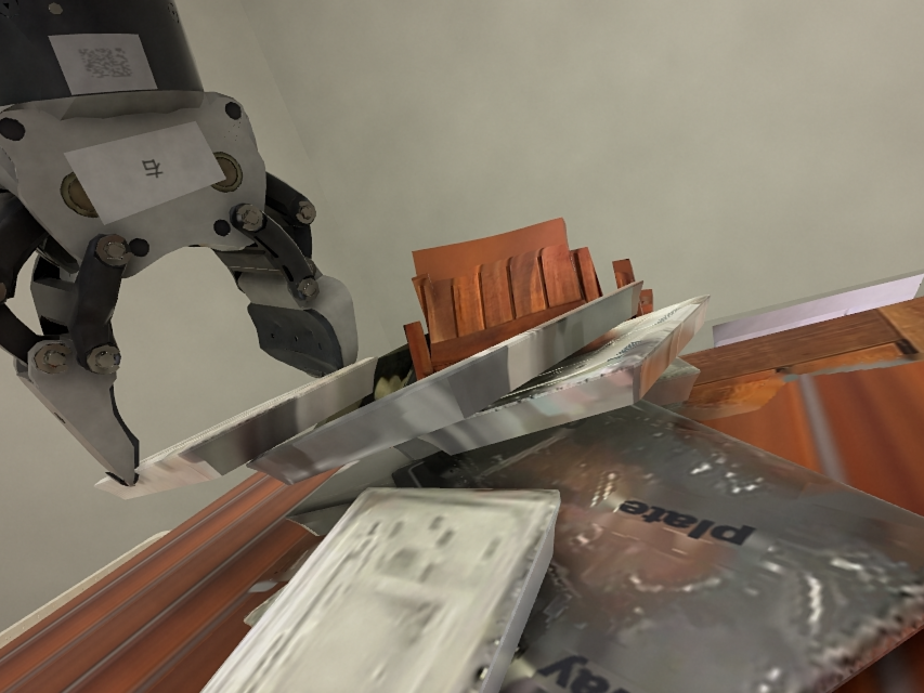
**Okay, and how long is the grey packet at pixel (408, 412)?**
approx. 134 mm

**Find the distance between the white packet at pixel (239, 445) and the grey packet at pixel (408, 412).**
approx. 65 mm

